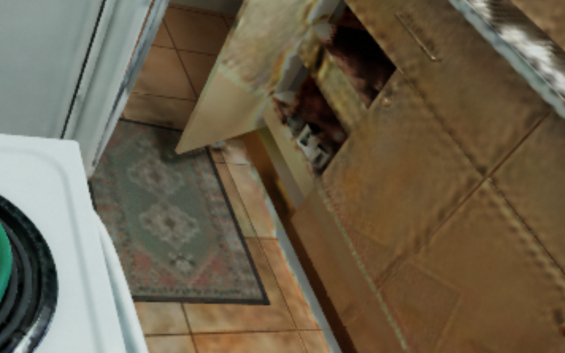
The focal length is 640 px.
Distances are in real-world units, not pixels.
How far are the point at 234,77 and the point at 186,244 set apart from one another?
0.538 meters

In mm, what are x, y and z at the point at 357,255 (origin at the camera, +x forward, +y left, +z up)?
(1842, -200, -222)

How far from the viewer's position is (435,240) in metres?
1.630

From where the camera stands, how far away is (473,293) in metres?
1.528

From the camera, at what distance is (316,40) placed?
82.72 inches

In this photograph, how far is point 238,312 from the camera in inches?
73.29

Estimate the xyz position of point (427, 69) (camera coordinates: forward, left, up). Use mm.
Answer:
(1689, -342, 259)

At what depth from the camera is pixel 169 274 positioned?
1830 millimetres

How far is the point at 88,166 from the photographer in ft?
3.334

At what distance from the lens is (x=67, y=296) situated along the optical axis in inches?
21.17

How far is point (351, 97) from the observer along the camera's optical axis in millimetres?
1939

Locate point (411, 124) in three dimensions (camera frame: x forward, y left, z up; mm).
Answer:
(1715, -312, 126)

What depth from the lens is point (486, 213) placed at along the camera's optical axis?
1521 mm
